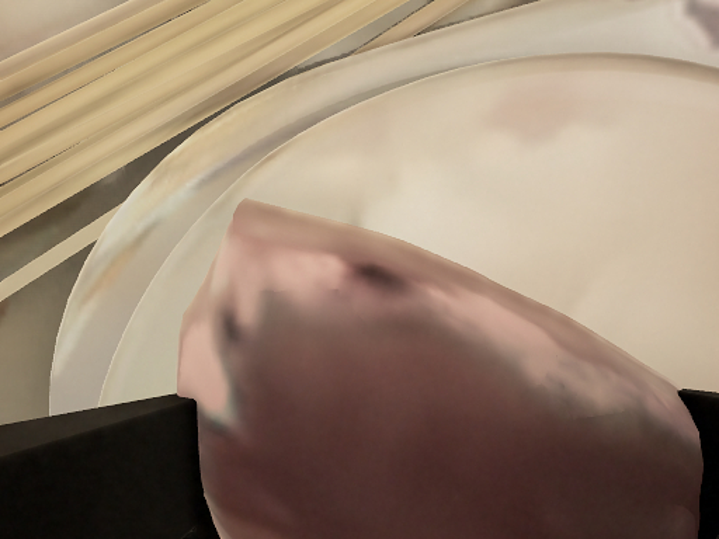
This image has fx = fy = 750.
how far the point at (642, 32) from the skewer located at (223, 38) -> about 68mm
how far the point at (339, 143) from the point at (239, 156) -> about 22mm
how far the point at (277, 209) from the point at (472, 62) -> about 58mm
how far the point at (458, 226) from the point at (511, 55) -> about 28mm
Which one is more in the foreground, the skewer located at (223, 38) or the point at (339, 143)? -> the point at (339, 143)
What distance separates the point at (511, 55) from the camera? -> about 110mm
What's the range from the camera to the point at (277, 209)? -> about 64mm
depth from camera for the point at (239, 156) -> about 114mm
